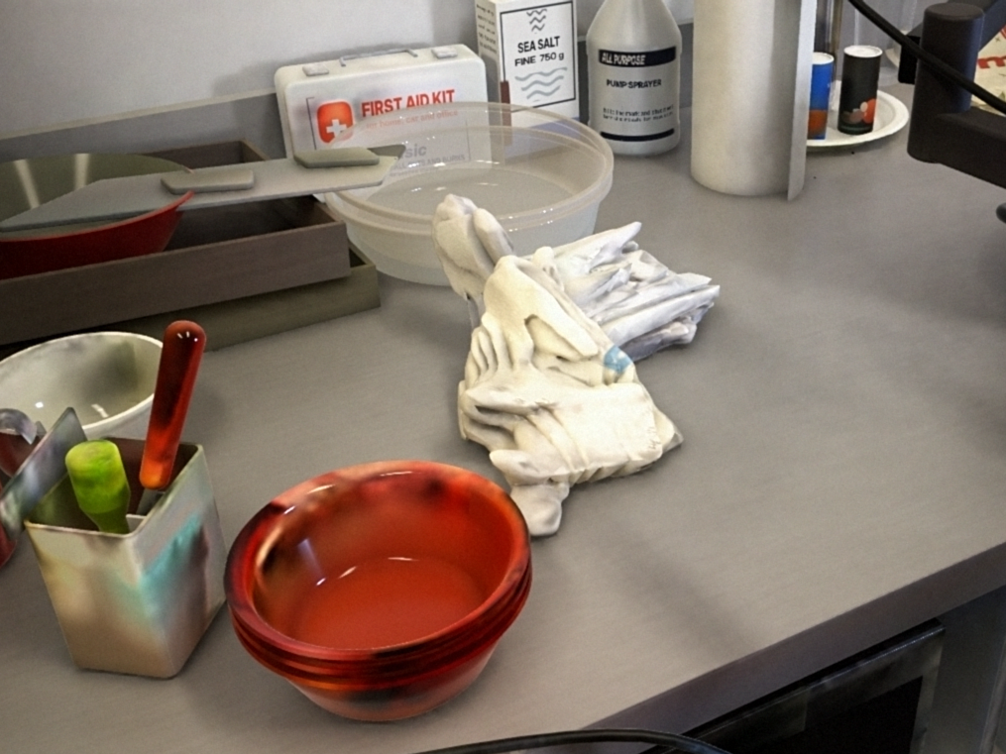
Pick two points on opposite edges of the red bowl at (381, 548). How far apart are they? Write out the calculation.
Real size ≈ 15.6 cm
Edge pixels: (224, 588), (530, 537)
Size in pixels = √((530 - 224)² + (588 - 537)²) = 310 px
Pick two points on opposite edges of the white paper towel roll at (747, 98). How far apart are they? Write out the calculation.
Real size ≈ 11.9 cm
Edge pixels: (691, 97), (809, 100)
Size in pixels = √((809 - 691)² + (100 - 97)²) = 118 px
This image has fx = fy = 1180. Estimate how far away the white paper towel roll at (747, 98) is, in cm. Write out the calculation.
Depth = focal length · real size / size in pixels = 1180 · 11.9 / 118 = 119.0 cm
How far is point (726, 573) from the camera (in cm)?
70.8
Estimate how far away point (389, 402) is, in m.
0.871
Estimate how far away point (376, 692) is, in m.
0.575
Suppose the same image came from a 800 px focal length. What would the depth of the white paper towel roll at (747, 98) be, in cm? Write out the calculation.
Depth = focal length · real size / size in pixels = 800 · 11.9 / 118 = 80.7 cm
